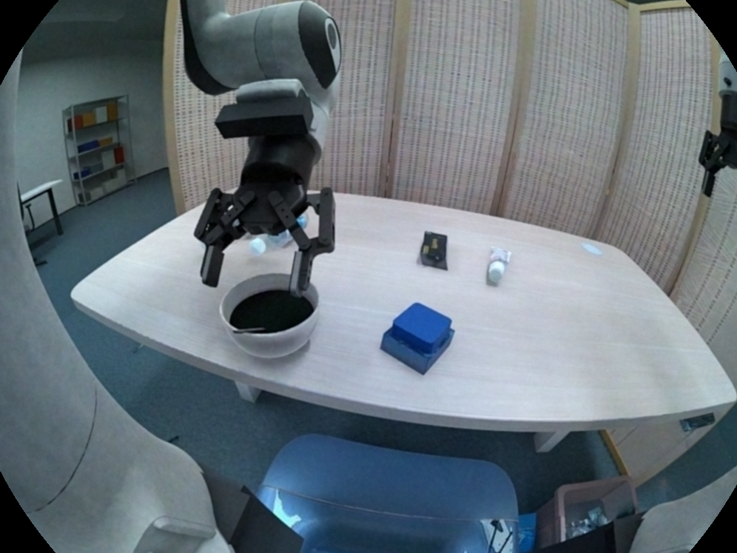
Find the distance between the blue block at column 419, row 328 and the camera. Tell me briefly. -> Maybe 320 millimeters.
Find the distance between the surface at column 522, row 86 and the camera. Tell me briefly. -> Maybe 765 millimeters.
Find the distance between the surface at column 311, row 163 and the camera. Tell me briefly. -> Maybe 288 millimeters.
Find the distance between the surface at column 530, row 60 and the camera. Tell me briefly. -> Maybe 702 millimeters.
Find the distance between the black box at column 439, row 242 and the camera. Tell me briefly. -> Maybe 562 millimeters.
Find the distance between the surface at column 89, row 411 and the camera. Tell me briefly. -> Maybe 80 millimeters.
